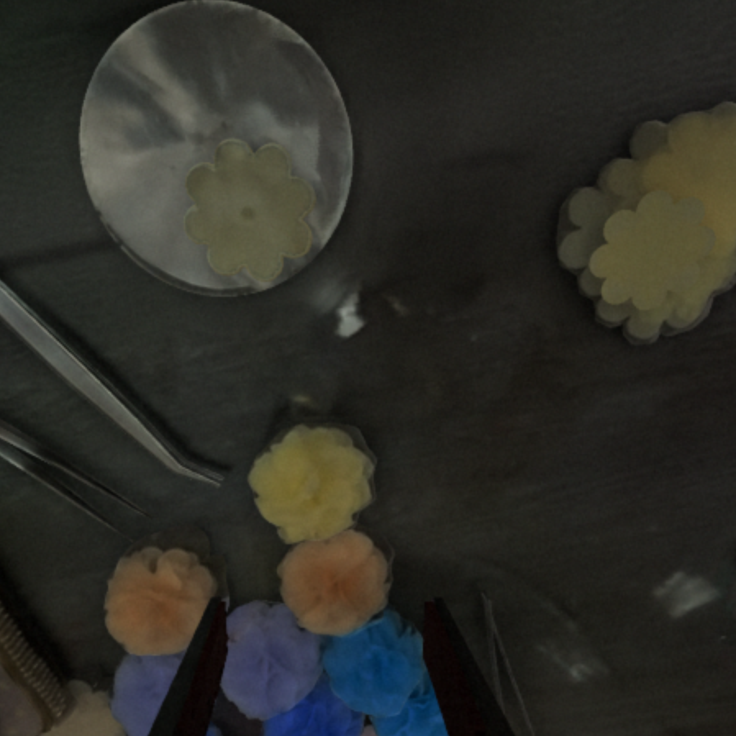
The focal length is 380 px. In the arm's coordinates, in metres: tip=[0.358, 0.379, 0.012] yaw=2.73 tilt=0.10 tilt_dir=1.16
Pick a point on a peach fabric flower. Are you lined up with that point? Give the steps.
Peach fabric flower: at (359, 590)
Where the gripper would land: (324, 566)
Error right in the image ≈ 0.015 m
Error up in the image ≈ -0.012 m
Image right, in the arm's axes = (cos(yaw), sin(yaw)) = (cos(2.73), sin(2.73)) = (-0.916, 0.400)
Image up, in the arm's axes = (-sin(yaw), cos(yaw)) = (-0.400, -0.916)
Move = error right · image right + error up · image up = 0.015 · (-0.916, 0.400) + (-0.012) · (-0.400, -0.916) = (-0.009, 0.017) m
New position = tip + move = (0.358, 0.379) + (-0.009, 0.017) = (0.349, 0.396) m
Distance to move = √((-0.009)² + 0.017²) = 0.019 m
Lined up (within 0.02 m)? 0.019 < 0.02, so yes
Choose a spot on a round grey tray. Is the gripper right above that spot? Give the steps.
Round grey tray: at (161, 61)
Where the gripper would land: (324, 566)
Error right in the image ≈ -0.057 m
Error up in the image ≈ 0.192 m
Image right, in the arm's axes = (cos(yaw), sin(yaw)) = (cos(2.73), sin(2.73)) = (-0.916, 0.400)
Image up, in the arm's axes = (-sin(yaw), cos(yaw)) = (-0.400, -0.916)
Move = error right · image right + error up · image up = -0.057 · (-0.916, 0.400) + 0.192 · (-0.400, -0.916) = (-0.025, -0.199) m
New position = tip + move = (0.358, 0.379) + (-0.025, -0.199) = (0.333, 0.180) m
Distance to move = √((-0.025)² + (-0.199)²) = 0.201 m
Lined up (within 0.02 m)? 0.201 ≥ 0.02, so no
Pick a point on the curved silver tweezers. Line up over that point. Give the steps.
Curved silver tweezers: at (9, 304)
Where the gripper would land: (324, 566)
Error right in the image ≈ -0.120 m
Error up in the image ≈ 0.111 m
Image right, in the arm's axes = (cos(yaw), sin(yaw)) = (cos(2.73), sin(2.73)) = (-0.916, 0.400)
Image up, in the arm's axes = (-sin(yaw), cos(yaw)) = (-0.400, -0.916)
Move = error right · image right + error up · image up = -0.120 · (-0.916, 0.400) + 0.111 · (-0.400, -0.916) = (0.066, -0.150) m
New position = tip + move = (0.358, 0.379) + (0.066, -0.150) = (0.424, 0.229) m
Distance to move = √(0.066² + (-0.150)²) = 0.164 m
Lined up before the move (within 0.02 m)? 0.164 ≥ 0.02, so no
